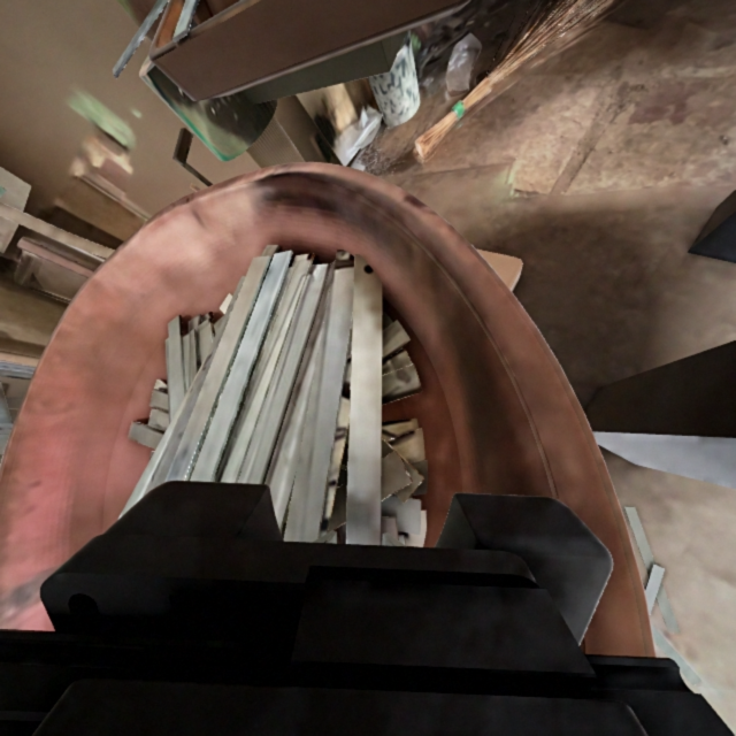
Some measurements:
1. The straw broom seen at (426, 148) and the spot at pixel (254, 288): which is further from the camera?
My answer is the straw broom seen at (426, 148).
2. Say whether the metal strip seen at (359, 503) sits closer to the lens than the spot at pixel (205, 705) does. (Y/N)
N.
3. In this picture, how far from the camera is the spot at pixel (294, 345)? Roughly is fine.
The depth is 7 inches.
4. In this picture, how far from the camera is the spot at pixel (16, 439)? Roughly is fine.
Around 10 inches.
